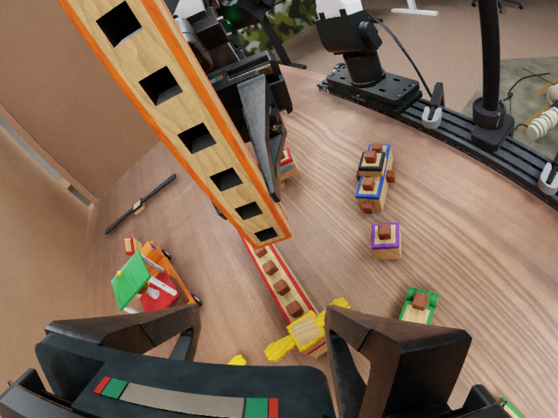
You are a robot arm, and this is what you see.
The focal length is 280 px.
Order the short rotor at (312, 335) and the orange-trimmed wooden beam at (140, 49) by distance to the camera: which is closest?
[A] the orange-trimmed wooden beam [B] the short rotor
-> A
Which is farther away in this picture, point (368, 105) or the blue-trimmed wooden block at (368, 190)?
[A] the blue-trimmed wooden block at (368, 190) [B] point (368, 105)
-> B
How far into the scene is point (508, 105), counting from the camera?
[A] 46.3 inches [B] 401.1 inches [C] 195.3 inches [D] 95.1 inches
-> A
Is the green-roofed toy at (135, 269) less than 5 inches away from where the picture was taken?
[A] Yes [B] No
-> B
what is distance of point (496, 78) to the camera
[A] 2.7 inches [B] 5.2 inches [C] 10.0 inches [D] 19.1 inches
-> C
At what distance from the camera does the main rotor at (137, 209) appear?
[A] 12.5 inches [B] 24.4 inches [C] 6.4 inches
-> B
Work out how far point (380, 294) is from the camera's viewpoint.
[A] 11.3 inches [B] 2.3 inches [C] 5.1 inches
-> A
Depth estimate for point (547, 311), please.
[A] 7.0 inches [B] 14.8 inches [C] 3.3 inches
-> A
